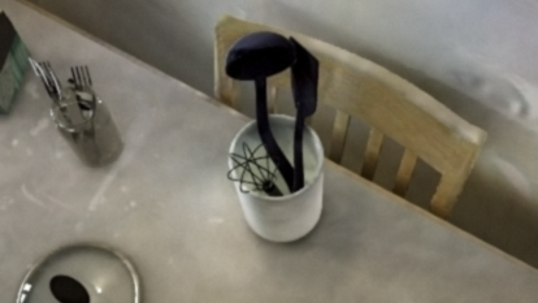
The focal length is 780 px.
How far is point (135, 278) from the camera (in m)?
1.11
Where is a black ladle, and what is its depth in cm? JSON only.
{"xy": [241, 63], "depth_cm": 97.2}
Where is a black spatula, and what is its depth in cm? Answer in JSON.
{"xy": [298, 72], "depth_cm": 97.8}
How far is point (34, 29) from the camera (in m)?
1.29
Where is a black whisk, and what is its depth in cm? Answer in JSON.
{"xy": [269, 191], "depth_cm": 104.8}
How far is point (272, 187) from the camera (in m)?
1.05
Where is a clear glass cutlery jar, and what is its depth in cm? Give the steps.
Pixel: (99, 131)
Endpoints: (65, 141), (110, 110)
Span in the image = sqrt((110 - 65)**2 + (141 - 110)**2) = 55 px
Physical span ~ 7.7 cm
Distance = focal length * physical span / span in the image = 780 * 7.7 / 55 = 109.2 cm
